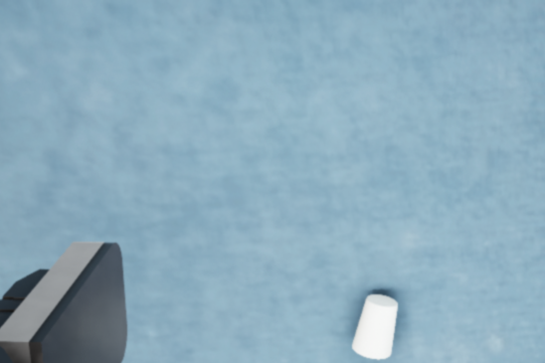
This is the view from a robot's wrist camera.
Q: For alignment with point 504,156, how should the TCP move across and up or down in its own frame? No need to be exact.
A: Right by 3 inches, then down by 2 inches.
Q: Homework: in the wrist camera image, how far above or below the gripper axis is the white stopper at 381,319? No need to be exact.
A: Down by 5 inches.
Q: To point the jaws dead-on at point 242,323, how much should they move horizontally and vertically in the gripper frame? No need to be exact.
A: Left by 2 inches, then down by 5 inches.
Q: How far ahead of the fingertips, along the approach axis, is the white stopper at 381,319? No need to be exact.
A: 9 inches.
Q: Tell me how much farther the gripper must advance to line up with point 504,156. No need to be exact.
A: 10 inches.
